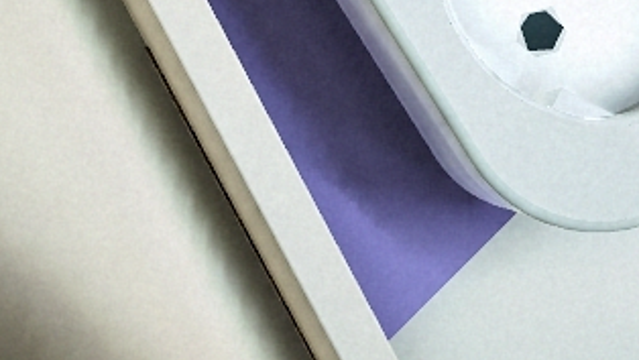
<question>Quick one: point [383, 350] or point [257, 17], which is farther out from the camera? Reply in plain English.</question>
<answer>It would be point [257, 17].</answer>
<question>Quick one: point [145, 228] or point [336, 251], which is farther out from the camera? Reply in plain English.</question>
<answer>It would be point [145, 228].</answer>
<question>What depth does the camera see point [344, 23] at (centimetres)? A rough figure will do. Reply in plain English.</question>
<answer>That's 18 cm.</answer>
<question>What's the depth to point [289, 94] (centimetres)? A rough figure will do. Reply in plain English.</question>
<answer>Roughly 18 cm from the viewpoint.</answer>
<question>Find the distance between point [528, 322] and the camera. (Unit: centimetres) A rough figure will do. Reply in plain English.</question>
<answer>Point [528, 322] sits about 18 cm away.</answer>
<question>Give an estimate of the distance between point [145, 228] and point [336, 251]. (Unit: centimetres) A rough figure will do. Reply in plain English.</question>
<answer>Close to 4 cm.</answer>
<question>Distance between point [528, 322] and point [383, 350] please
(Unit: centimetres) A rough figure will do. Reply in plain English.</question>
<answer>Somewhere around 4 cm.</answer>
